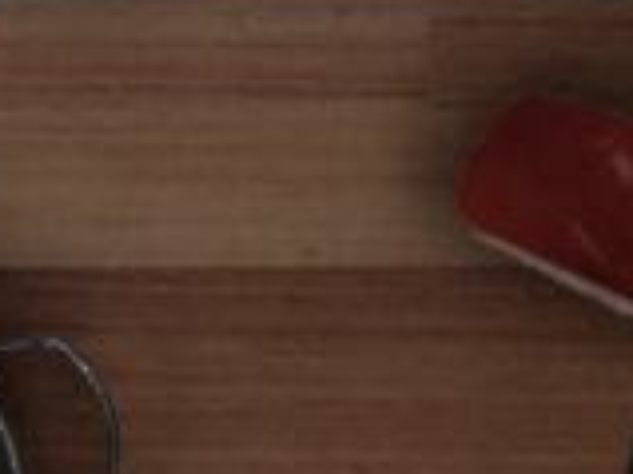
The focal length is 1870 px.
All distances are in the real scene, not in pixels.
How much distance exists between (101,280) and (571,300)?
9.0cm

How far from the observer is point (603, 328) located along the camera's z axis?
0.359 meters

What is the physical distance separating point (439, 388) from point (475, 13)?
73 mm

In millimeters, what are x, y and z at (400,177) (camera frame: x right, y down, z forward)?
(16, -11, 361)

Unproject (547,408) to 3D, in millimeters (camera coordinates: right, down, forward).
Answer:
(44, 33, 357)

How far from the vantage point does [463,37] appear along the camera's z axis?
0.365 metres

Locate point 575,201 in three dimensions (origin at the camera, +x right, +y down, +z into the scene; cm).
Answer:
(4.5, -0.6, 33.2)

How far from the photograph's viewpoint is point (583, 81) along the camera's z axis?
1.198 ft

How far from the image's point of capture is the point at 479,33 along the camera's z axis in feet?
1.198

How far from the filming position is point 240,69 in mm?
362

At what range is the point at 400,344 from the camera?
35.7 cm

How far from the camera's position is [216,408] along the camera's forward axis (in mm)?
353

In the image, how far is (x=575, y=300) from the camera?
359 mm

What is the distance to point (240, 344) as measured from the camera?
35.5 centimetres

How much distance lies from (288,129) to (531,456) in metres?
0.078
